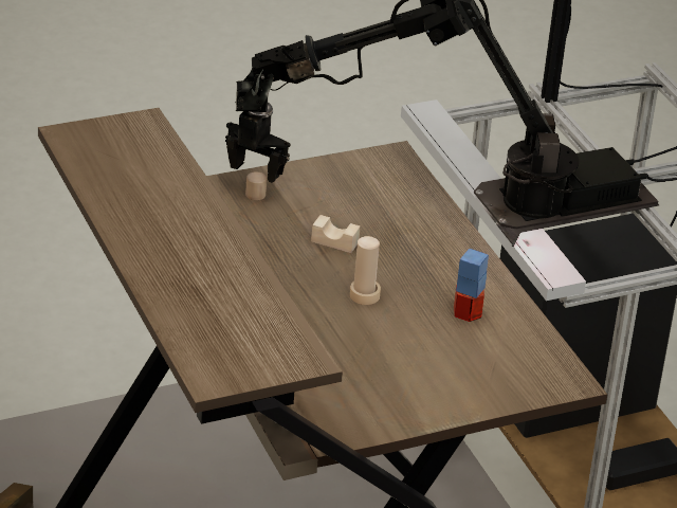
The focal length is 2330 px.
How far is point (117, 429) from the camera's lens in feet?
11.735

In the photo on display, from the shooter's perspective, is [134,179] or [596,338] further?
[596,338]

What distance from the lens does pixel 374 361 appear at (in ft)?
10.050

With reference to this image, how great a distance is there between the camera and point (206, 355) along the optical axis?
2.837 metres

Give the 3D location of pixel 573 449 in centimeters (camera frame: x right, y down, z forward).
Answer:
(38.4, 31.9, 379.9)

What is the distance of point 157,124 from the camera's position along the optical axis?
325.3 cm

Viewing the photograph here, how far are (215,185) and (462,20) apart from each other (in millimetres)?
458

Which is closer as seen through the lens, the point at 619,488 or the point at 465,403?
the point at 465,403

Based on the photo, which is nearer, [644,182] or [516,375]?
[516,375]

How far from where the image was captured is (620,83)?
3.739m

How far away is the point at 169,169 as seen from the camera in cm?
316.2

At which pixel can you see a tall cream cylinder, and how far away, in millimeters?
(364, 247), 3118 millimeters

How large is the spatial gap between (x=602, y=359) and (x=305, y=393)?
0.903 metres

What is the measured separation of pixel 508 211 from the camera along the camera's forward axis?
3.364m

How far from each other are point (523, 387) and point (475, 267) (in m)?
0.177

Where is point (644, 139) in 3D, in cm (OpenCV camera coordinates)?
(50.2, -18.8, 381.8)

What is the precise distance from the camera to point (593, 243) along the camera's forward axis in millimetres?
3752

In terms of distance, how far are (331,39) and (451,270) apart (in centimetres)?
36.1
